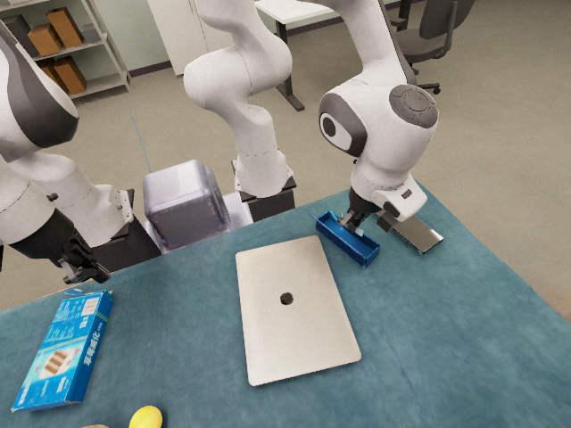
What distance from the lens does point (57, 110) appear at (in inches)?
15.67

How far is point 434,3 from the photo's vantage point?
175.4cm

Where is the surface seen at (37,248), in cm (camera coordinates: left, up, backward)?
(34.9, -4.8, -41.5)

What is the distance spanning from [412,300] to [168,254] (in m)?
0.597

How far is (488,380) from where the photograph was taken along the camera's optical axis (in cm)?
50.1

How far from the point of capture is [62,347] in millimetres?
584

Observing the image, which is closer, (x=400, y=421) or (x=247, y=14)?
(x=400, y=421)

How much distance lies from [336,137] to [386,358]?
1.341ft

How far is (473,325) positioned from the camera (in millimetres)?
563

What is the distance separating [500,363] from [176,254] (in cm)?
72.4

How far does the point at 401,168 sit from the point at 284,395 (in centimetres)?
43.4

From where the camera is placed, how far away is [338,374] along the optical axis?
0.534 metres

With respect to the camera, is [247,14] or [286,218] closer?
[247,14]

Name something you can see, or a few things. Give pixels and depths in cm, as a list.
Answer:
- dark blue long box (364,253): 69.7 cm
- black smartphone (431,238): 69.4 cm
- silver laptop (281,325): 59.3 cm

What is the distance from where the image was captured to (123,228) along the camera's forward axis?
33.20 inches

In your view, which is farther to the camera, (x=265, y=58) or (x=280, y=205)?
(x=280, y=205)

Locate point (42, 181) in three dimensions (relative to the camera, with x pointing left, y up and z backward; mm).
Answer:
(548, 73, -664)

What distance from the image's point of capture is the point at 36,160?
671 mm
